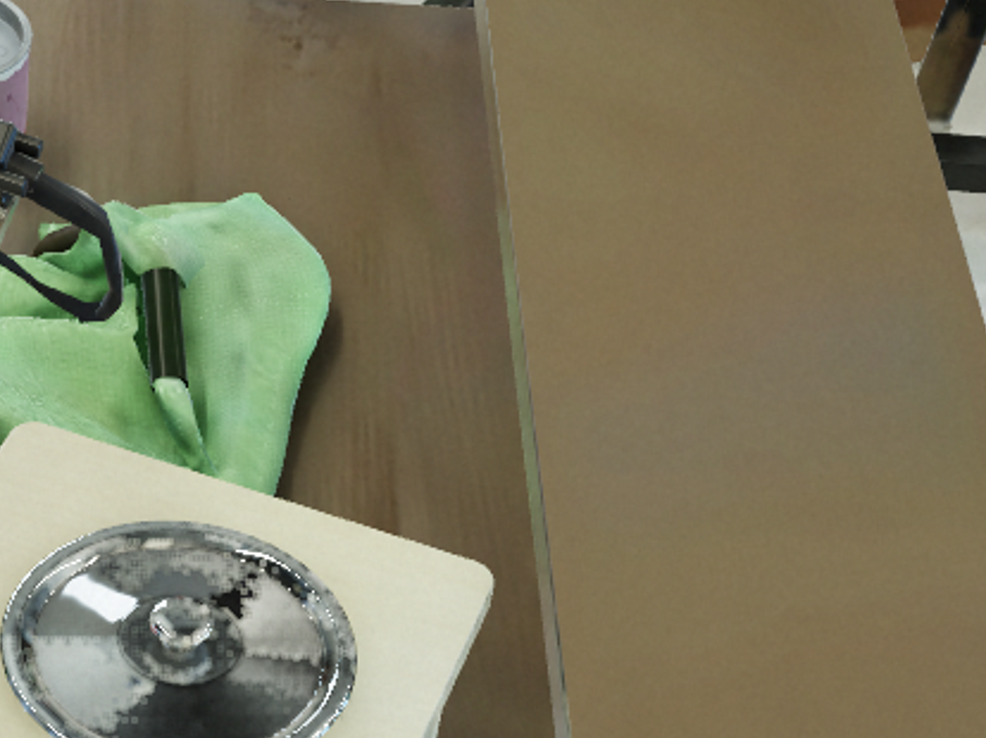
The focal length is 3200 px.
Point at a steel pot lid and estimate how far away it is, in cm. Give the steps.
Location: (155, 655)
Endpoints: (0, 651), (357, 651)
Size in the image = 357 − 0 = 357 px
True size ≈ 9.9 cm
Depth = focal length × true size / size in the image = 3200 × 9.9 / 357 = 88.7 cm
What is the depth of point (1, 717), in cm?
86.4
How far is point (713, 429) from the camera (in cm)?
94.8
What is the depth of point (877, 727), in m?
0.862
